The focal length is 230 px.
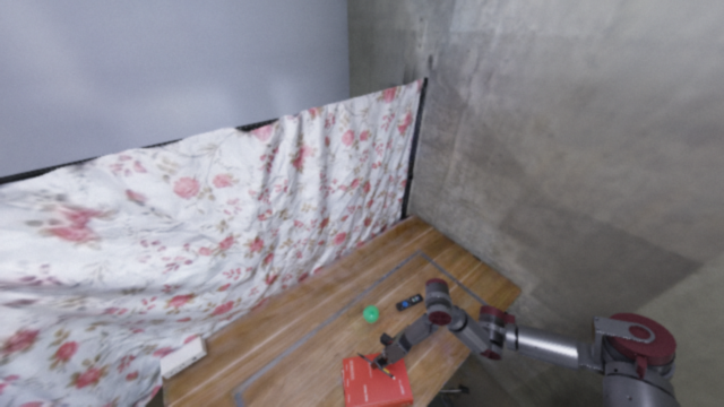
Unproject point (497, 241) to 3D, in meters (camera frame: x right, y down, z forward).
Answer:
(0.691, 0.194, 1.174)

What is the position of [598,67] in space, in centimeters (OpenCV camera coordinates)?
(70.5, -40.6, 68.4)

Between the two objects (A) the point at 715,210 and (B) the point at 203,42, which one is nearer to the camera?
(A) the point at 715,210

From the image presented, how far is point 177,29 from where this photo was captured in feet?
3.425

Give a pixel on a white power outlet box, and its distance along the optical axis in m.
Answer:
(196,345), 0.939 m

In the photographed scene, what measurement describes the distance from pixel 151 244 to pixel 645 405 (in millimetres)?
1166

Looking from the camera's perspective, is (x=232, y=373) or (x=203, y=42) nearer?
(x=232, y=373)

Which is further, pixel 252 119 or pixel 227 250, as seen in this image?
pixel 252 119

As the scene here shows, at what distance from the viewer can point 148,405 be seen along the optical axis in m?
1.497

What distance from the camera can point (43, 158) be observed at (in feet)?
3.191

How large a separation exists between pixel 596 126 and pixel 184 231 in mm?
1323

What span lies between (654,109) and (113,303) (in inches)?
62.61

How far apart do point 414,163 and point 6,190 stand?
1.438 meters

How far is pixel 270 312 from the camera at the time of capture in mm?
1086

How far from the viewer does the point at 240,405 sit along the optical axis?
0.828 meters

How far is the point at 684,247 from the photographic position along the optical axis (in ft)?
2.230

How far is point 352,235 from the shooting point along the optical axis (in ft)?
4.348

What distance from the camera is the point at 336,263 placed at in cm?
129.4
